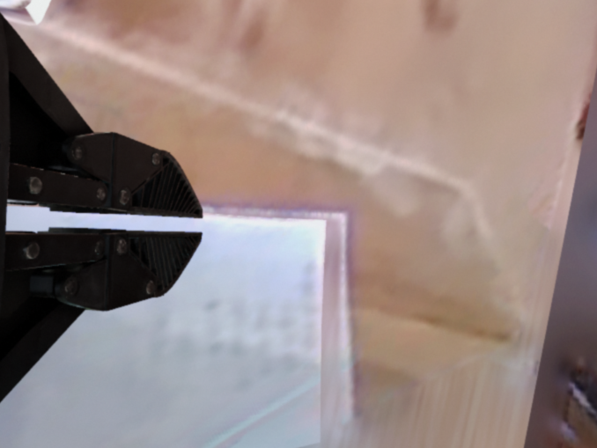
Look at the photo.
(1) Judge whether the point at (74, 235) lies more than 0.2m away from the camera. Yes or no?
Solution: no
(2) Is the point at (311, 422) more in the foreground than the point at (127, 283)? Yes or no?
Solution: no
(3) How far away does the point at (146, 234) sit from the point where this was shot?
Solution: about 0.149m
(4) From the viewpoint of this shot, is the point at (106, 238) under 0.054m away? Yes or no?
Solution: no
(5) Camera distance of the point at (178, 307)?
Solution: about 0.216m
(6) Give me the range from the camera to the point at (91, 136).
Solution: about 0.119m
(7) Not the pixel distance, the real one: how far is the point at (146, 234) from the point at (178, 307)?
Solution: about 0.079m
